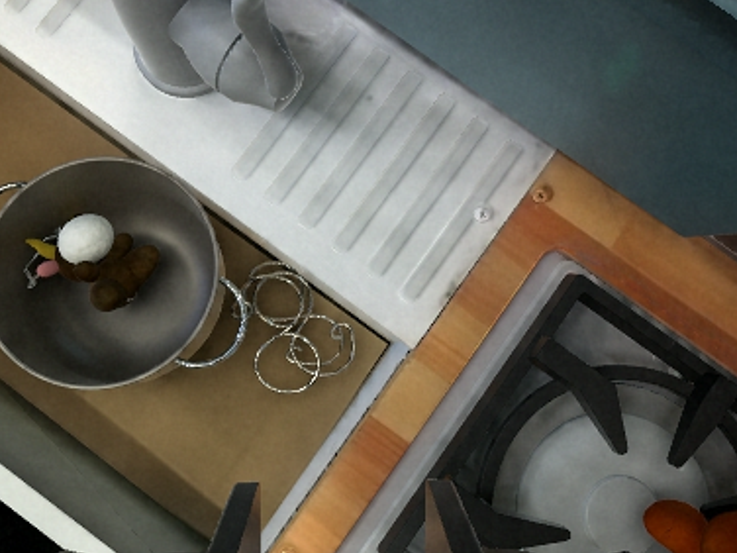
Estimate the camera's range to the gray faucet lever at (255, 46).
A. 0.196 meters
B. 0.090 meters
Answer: A
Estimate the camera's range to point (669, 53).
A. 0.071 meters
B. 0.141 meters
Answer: B
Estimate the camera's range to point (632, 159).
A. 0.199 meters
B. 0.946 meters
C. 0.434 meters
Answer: A
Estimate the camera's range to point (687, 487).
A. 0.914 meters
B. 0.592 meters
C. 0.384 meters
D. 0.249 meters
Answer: D
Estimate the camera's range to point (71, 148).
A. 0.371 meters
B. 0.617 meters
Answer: A
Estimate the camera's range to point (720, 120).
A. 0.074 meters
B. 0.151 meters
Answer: B
